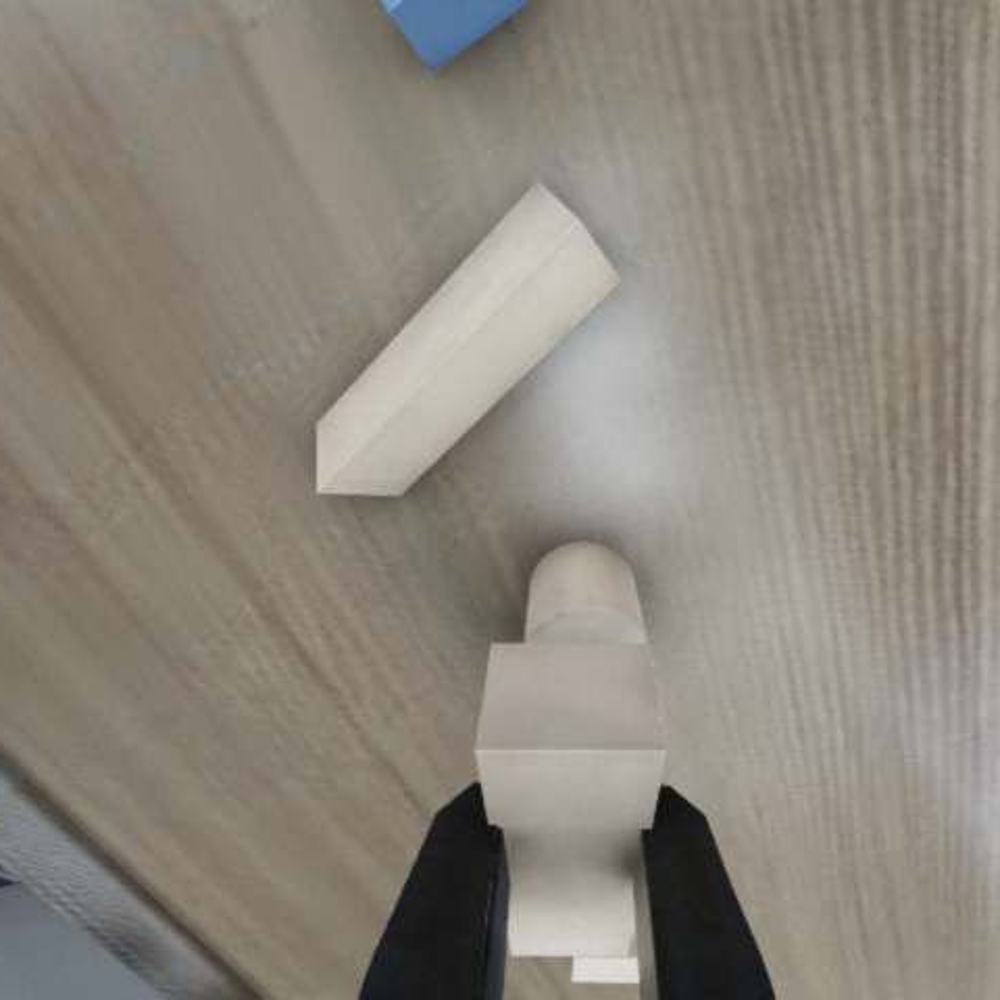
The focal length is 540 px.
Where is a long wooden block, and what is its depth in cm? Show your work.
Pixel: (603, 769)
Edges: (483, 800), (656, 800)
Span in pixels = 656 - 483 = 173 px
Physical span ≈ 2.8 cm
Depth = focal length · physical span / span in pixels = 540 · 2.8 / 173 = 8.7 cm
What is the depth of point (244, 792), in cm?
18.4
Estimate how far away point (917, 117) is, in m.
0.11
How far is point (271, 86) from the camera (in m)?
0.10
